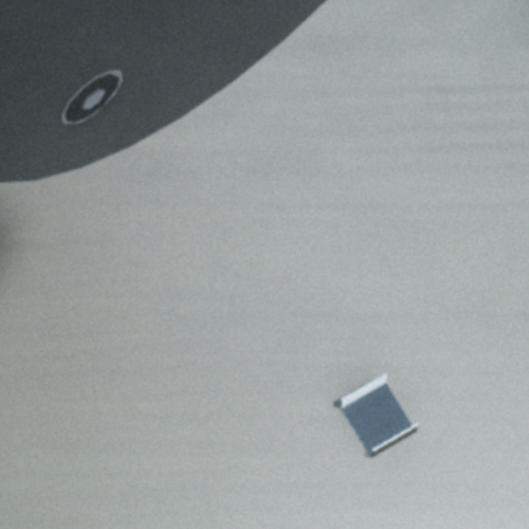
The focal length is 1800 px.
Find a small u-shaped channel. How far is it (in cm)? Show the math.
Pixel: (374, 426)
Edge pixels: (361, 386), (396, 443)
Size in the image = √((396 − 361)² + (443 − 386)²) = 67 px
Real size ≈ 1.3 cm
Depth = focal length × real size ÷ size in the image = 1800 × 1.3 ÷ 67 = 34.9 cm
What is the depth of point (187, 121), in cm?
37.0
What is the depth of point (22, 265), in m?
0.36
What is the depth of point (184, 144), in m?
0.37
